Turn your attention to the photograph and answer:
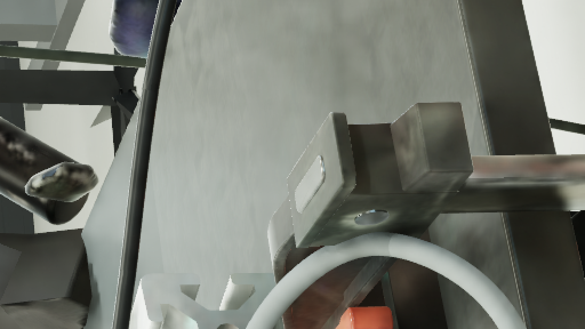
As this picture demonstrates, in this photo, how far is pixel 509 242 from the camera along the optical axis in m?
0.442

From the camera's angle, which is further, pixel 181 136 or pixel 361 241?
pixel 181 136

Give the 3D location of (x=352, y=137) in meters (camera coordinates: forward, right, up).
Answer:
(0.417, 0.012, 0.005)

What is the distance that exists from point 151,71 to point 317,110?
50mm

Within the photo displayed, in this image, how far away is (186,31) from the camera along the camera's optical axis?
685mm

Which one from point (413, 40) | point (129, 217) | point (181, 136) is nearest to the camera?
point (413, 40)

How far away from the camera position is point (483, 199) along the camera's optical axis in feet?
1.425

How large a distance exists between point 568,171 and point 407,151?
3.8 cm

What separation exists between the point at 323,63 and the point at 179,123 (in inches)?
5.72

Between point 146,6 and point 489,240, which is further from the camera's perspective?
point 146,6

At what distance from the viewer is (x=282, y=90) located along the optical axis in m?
0.588

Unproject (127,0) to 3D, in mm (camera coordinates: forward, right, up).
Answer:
(817, -64, 64)

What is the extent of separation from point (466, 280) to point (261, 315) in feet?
0.165

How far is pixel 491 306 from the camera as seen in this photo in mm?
412

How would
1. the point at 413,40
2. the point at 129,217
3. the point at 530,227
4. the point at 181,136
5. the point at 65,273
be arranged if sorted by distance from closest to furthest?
the point at 530,227 < the point at 413,40 < the point at 129,217 < the point at 181,136 < the point at 65,273

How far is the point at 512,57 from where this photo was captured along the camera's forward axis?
46.5 cm

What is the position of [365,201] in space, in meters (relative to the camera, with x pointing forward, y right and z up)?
(0.415, 0.014, -0.007)

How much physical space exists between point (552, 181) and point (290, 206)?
54 mm

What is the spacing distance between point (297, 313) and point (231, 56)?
17.0 cm

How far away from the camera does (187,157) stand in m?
0.683

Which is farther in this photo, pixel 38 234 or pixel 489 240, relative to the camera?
pixel 38 234

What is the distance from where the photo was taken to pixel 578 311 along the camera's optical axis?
43.8cm

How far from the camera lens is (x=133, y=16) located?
81.7 cm
